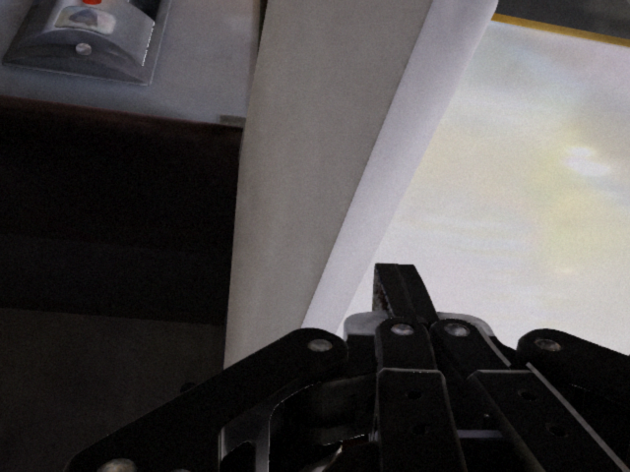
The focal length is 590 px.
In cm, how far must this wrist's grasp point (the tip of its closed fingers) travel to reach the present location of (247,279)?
9.9

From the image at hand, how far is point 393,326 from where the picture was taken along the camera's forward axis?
4.93 inches

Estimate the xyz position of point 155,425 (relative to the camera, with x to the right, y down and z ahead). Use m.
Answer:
(-0.025, 0.030, 0.093)

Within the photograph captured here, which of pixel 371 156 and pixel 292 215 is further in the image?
pixel 292 215

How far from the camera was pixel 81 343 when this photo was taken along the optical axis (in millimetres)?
600

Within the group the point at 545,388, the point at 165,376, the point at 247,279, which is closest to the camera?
the point at 545,388

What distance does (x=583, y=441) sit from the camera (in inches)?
3.43

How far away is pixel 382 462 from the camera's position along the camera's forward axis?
0.08 metres

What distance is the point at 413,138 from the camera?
0.283ft

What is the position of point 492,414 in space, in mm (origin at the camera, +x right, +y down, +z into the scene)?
(29, 29, 97)

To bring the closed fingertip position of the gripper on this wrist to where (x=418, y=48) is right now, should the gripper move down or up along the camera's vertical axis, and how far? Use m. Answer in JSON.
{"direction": "up", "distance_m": 0.040}

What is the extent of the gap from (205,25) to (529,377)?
1.644 feet

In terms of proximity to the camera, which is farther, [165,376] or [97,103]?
[165,376]

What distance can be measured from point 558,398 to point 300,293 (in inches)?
2.19

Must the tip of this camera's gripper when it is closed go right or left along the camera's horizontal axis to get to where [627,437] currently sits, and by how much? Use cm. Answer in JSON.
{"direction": "right", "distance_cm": 3.9}

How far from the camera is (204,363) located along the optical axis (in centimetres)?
61.4

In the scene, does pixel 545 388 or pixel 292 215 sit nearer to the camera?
pixel 545 388

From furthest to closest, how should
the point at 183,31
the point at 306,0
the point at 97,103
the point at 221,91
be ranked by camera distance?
the point at 183,31, the point at 221,91, the point at 97,103, the point at 306,0

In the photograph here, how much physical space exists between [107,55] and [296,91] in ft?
1.08

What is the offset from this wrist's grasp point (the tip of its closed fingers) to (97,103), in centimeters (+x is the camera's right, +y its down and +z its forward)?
(-18.3, -11.5, 26.5)

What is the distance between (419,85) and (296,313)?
6.6 centimetres

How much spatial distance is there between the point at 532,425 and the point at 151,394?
0.54 metres

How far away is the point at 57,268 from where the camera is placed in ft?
1.84

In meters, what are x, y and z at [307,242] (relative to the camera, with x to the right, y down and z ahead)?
(-0.002, 0.001, 0.129)

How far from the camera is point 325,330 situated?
0.12 m

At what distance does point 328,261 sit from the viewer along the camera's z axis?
0.11 metres

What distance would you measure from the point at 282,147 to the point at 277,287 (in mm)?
53
